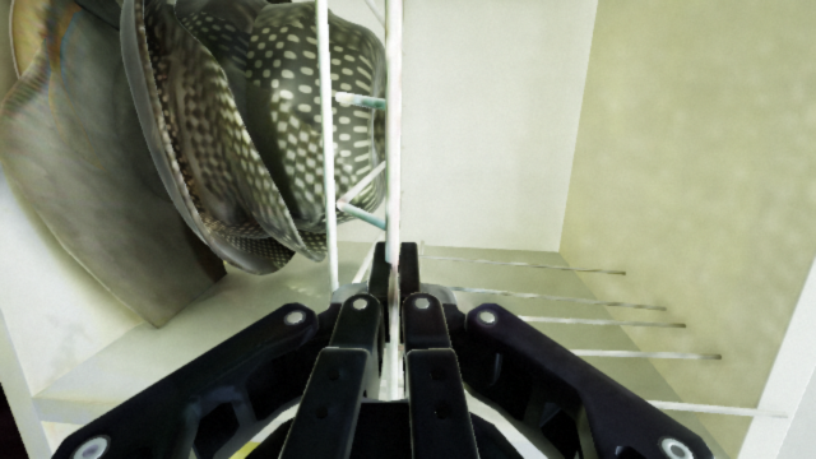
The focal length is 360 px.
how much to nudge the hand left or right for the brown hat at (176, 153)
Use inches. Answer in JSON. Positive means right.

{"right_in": -5.5}

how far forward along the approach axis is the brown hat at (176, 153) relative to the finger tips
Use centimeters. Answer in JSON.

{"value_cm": 9.3}

